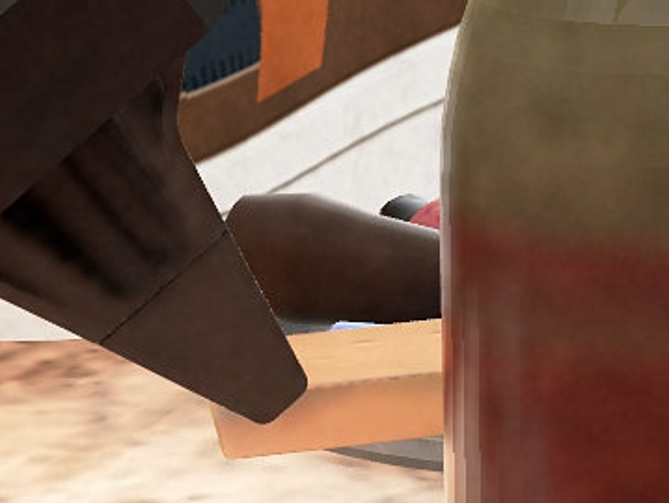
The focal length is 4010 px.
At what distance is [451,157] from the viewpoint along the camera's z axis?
1.996ft

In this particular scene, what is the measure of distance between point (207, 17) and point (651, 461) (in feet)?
0.30

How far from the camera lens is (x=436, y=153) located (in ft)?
3.09

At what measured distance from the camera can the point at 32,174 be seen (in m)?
0.58

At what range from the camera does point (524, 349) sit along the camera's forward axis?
598 millimetres

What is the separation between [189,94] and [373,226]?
5.9 centimetres

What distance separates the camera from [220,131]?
0.86 meters

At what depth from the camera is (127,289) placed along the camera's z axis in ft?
2.12

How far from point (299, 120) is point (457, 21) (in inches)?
3.03

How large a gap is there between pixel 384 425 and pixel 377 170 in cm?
24.9

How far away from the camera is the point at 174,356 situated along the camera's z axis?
65.3 cm

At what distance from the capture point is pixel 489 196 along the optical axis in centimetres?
59.9

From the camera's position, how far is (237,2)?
867 millimetres

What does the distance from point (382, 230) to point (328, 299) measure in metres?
0.02

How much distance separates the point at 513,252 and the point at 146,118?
71mm

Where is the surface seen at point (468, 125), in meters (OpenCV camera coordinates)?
(0.020, -0.019, 0.602)

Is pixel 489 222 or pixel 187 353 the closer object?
pixel 489 222

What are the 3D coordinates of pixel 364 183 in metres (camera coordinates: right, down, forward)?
(0.007, -0.016, 0.914)

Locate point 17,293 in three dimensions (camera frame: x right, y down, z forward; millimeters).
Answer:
(-50, 7, 635)
